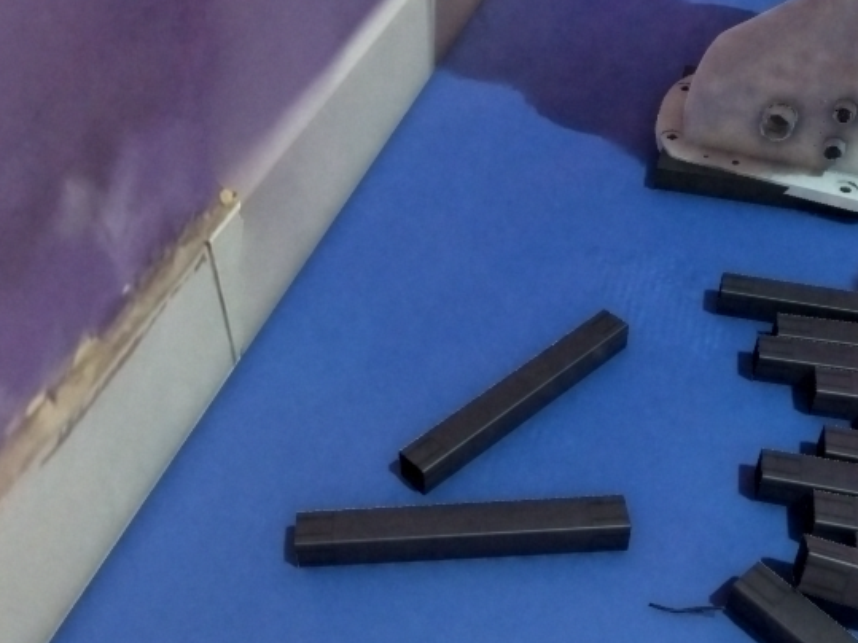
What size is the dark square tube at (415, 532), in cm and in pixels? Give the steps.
Real size ≈ 16.8 cm
Endpoints: (294, 539), (630, 522)
Size in the image = √((630 - 294)² + (539 - 522)²) = 336 px
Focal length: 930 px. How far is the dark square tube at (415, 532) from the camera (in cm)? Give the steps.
Distance from the camera = focal length · real size / size in the image = 930 · 16.8 / 336 = 46.5 cm
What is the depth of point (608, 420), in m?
0.545
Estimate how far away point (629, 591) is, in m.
0.461
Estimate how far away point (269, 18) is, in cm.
57.9
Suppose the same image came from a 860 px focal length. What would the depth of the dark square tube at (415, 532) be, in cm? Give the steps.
Distance from the camera = focal length · real size / size in the image = 860 · 16.8 / 336 = 43.0 cm
